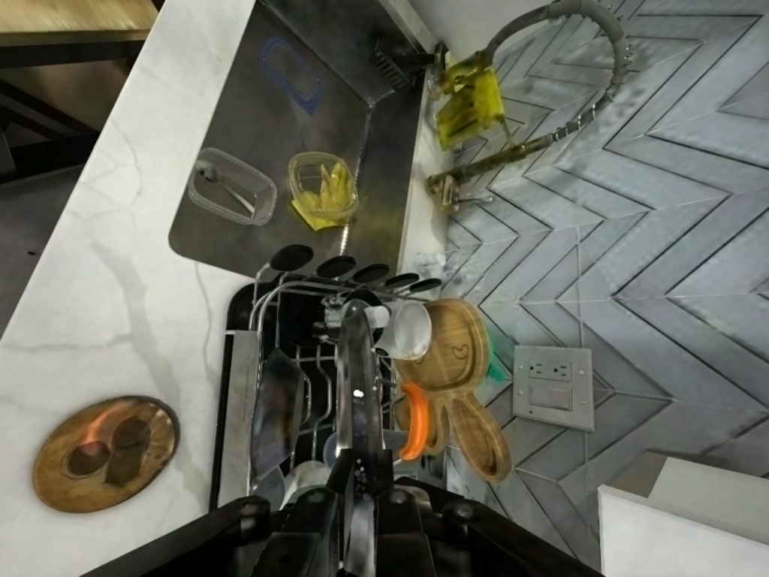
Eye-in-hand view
> What is the projected distance from the fingertips to the metallic dish near x=274, y=432 along the approach direction?
Options: 14 cm | 25 cm
14 cm
> Which way and how far, horizontally and vertically, to line the fingers up with the round coaster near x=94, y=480?
Options: 27 cm right, then 8 cm up | 27 cm right, then 8 cm down | 27 cm left, then 8 cm down | 27 cm left, then 8 cm up
27 cm left, then 8 cm down
> How much left-right adjustment before the fingers are lined up with the metallic dish near x=274, y=432?
Options: 9 cm right | 9 cm left
9 cm left
> How far to go forward till I'm level with the round coaster?
Options: 25 cm | 16 cm | 7 cm | 10 cm
16 cm
